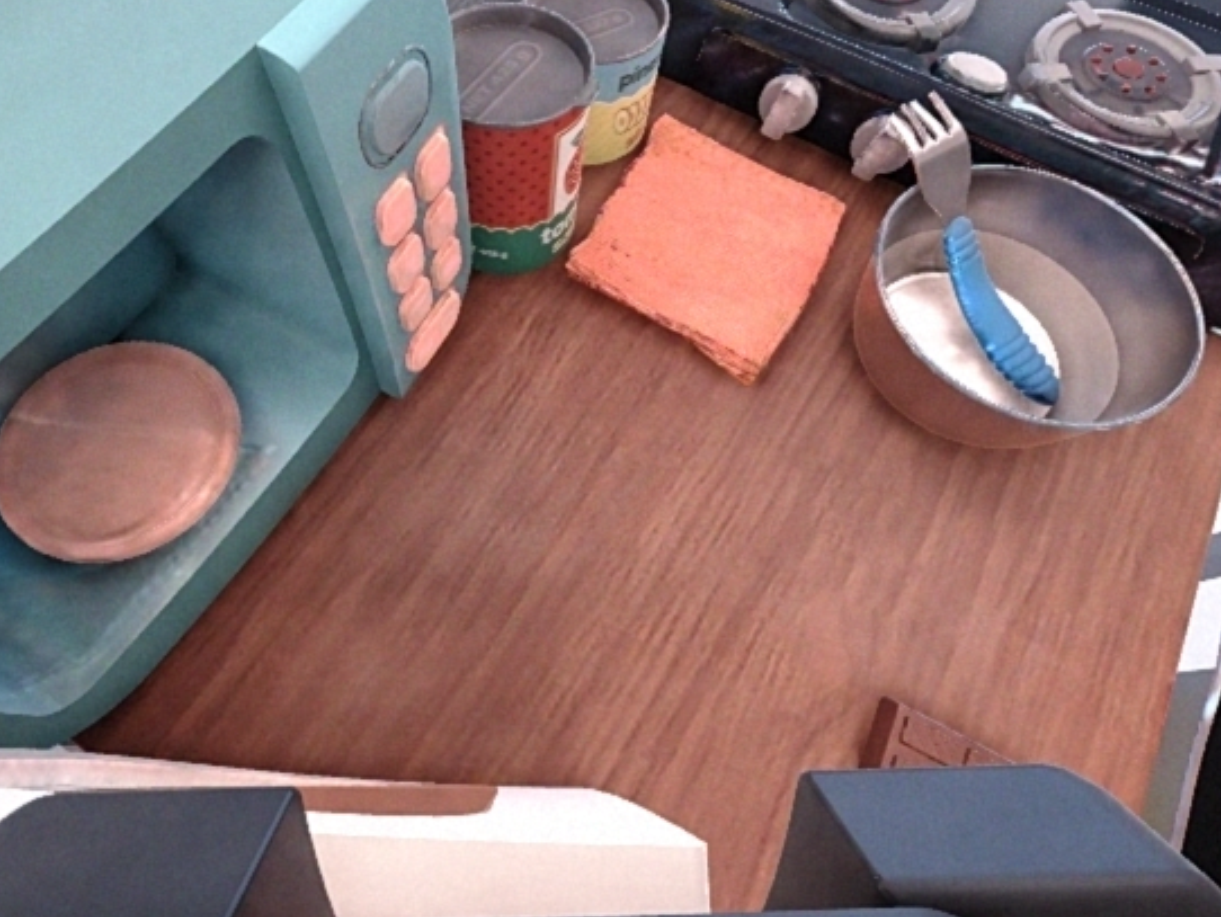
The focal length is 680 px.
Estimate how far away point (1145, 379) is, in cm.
25.6
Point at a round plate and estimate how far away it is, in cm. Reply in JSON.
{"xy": [134, 465], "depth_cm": 23.2}
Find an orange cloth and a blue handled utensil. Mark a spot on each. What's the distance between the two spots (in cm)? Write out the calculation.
Orange cloth: pixel (699, 251), depth ≈ 30.4 cm
Blue handled utensil: pixel (951, 149), depth ≈ 26.7 cm
Difference in the image plane ≈ 9.4 cm
Depth difference = 30.4 − 26.7 = 3.7 cm
Distance = √(difference in the image plane² + depth difference²) = √(9.4² + 3.7²) = 10.1 cm
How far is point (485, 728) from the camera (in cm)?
23.4
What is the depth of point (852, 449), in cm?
27.7
